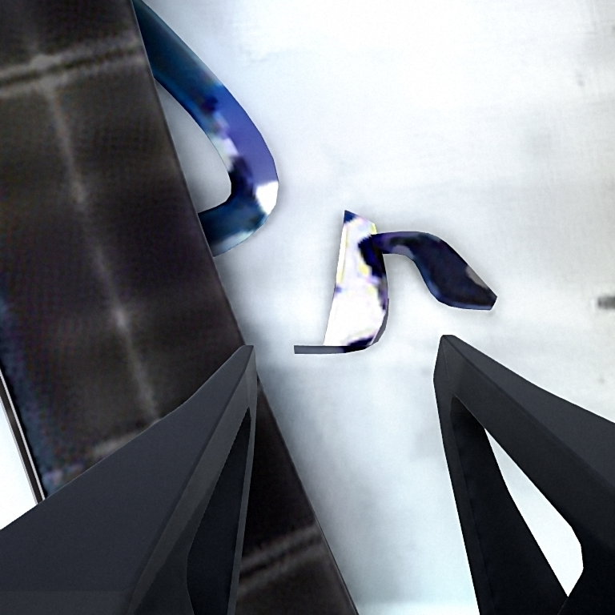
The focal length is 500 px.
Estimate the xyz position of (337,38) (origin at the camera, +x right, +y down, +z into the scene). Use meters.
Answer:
(0.011, -0.094, 0.174)

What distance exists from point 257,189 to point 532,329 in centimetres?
10.3

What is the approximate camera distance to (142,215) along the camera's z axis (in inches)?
5.67

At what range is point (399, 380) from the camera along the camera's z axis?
0.166 meters

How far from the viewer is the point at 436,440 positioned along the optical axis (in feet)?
0.539

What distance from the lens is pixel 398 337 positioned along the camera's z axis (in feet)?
0.547

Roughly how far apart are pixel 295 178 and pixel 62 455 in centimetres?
11.1

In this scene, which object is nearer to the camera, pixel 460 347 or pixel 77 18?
pixel 460 347

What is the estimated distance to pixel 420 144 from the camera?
0.171 metres

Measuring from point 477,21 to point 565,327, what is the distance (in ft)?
0.363

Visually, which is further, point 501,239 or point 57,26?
point 501,239

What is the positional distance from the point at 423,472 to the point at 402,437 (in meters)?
0.013

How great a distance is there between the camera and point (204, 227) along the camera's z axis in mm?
164

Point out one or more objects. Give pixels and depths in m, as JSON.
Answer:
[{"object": "blue strap", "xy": [174, 58], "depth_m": 0.168}]

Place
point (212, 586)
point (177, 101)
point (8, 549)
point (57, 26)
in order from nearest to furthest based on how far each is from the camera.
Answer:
point (8, 549) → point (212, 586) → point (57, 26) → point (177, 101)

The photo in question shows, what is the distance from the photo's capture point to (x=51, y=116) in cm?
14.1

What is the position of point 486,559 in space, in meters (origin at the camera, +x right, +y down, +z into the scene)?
(0.033, 0.046, 0.091)

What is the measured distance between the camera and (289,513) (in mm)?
143
